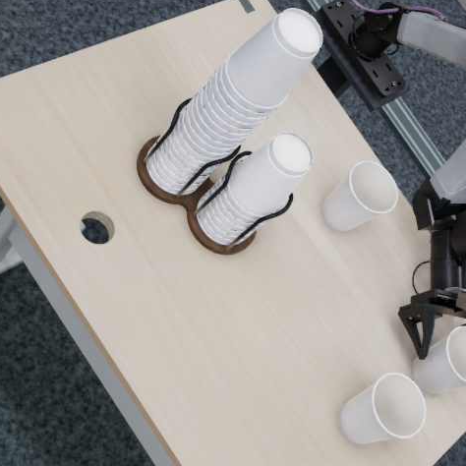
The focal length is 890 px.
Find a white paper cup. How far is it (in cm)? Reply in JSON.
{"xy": [338, 208], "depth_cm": 137.3}
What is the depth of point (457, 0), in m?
3.080
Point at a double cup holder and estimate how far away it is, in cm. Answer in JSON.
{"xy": [153, 190], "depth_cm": 127.0}
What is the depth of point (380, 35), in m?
1.506
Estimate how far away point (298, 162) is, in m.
1.155
